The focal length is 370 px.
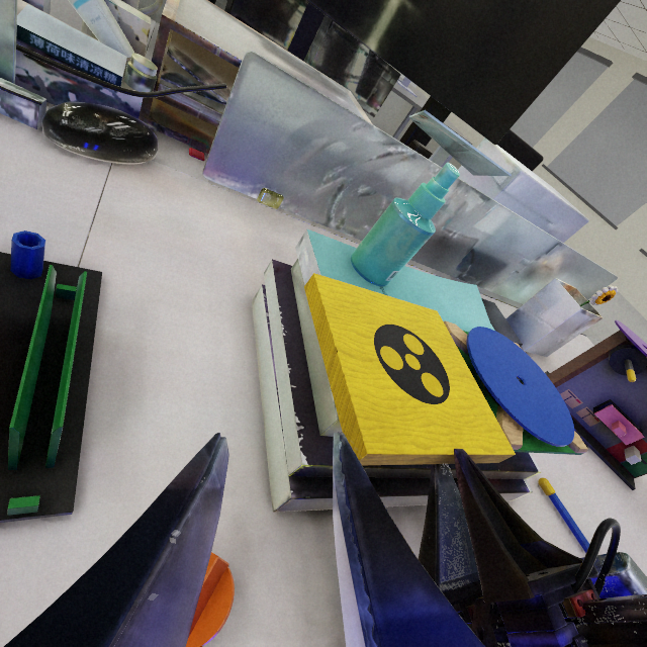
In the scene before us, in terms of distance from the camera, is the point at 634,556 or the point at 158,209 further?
the point at 634,556

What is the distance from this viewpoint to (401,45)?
605 mm

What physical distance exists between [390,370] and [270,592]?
0.522ft

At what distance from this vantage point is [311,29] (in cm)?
147.4

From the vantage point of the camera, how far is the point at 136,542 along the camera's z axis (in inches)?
2.86

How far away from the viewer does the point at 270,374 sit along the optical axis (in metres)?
0.317

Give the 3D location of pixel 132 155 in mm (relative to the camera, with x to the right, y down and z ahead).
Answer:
(-218, -193, 426)

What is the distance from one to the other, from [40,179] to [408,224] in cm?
34.5

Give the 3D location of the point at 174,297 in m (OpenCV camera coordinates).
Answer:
(-0.138, -0.024, 0.345)

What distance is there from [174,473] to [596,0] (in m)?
0.914

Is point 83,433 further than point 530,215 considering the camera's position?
No

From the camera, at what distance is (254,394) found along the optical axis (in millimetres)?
322

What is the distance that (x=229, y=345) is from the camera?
34.3 cm

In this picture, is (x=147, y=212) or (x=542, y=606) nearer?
(x=542, y=606)

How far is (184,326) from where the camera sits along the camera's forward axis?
1.082 ft

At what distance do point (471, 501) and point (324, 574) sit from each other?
124 millimetres

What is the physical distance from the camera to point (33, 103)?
0.374 m
